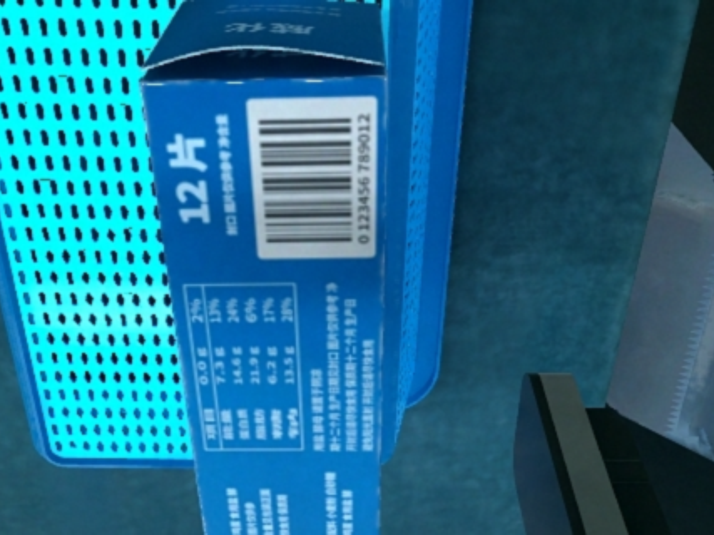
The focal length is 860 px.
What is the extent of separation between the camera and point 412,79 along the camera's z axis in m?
0.365

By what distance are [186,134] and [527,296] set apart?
1.299ft

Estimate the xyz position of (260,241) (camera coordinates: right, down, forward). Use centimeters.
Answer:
(-2.1, -0.6, 18.2)

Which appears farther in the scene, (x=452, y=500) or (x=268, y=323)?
(x=452, y=500)

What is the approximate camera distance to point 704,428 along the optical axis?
78.3 centimetres

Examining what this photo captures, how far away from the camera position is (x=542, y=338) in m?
0.553

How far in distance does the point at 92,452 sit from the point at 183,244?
12.71 inches

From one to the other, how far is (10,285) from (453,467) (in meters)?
0.338

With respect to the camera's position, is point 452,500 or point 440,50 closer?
point 440,50

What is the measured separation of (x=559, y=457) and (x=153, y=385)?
358 mm

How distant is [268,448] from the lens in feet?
0.699

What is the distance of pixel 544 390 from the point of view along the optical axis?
12.4 centimetres

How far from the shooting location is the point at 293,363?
199 millimetres

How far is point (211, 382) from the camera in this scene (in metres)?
0.202

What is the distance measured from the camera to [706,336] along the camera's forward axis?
76.3 cm

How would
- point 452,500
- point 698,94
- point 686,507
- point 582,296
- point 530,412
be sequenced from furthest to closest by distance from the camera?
point 686,507 → point 698,94 → point 452,500 → point 582,296 → point 530,412

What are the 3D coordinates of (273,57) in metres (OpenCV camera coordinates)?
(-0.017, -0.042, 0.173)

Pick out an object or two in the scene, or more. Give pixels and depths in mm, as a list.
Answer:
- dark blue snack box [298, 246]: 182 mm
- blue basket [61, 432]: 460 mm
